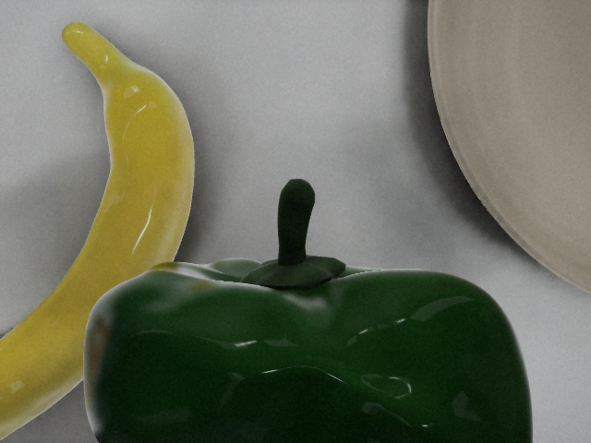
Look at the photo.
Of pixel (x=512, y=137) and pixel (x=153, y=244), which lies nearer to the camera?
Pixel (x=153, y=244)
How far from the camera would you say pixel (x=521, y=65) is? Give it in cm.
About 19 cm
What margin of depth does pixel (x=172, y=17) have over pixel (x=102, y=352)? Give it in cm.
About 14 cm
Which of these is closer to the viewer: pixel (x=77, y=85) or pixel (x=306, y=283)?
Pixel (x=306, y=283)
